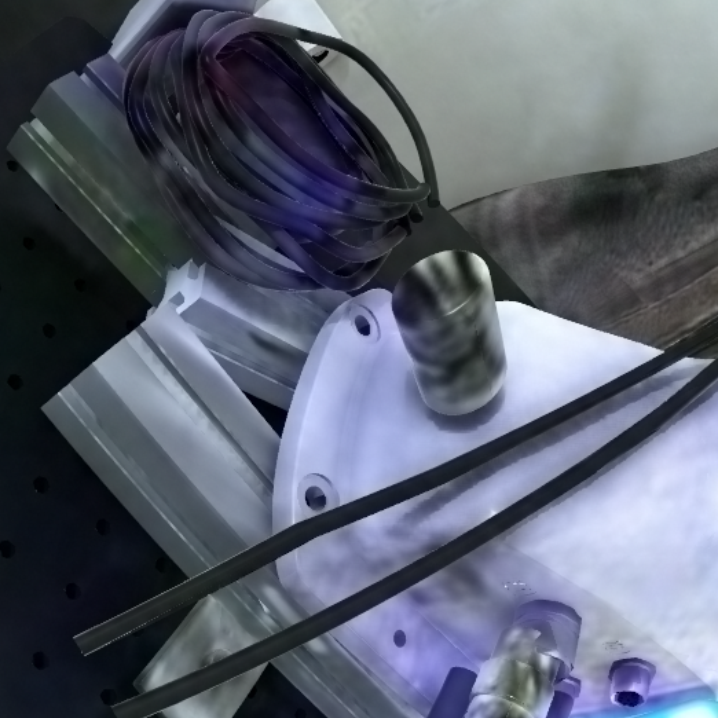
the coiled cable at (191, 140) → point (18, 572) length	0.148 m
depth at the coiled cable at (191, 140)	0.218 m
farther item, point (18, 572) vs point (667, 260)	point (667, 260)
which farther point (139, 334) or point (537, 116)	point (537, 116)
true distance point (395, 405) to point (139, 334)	0.086 m
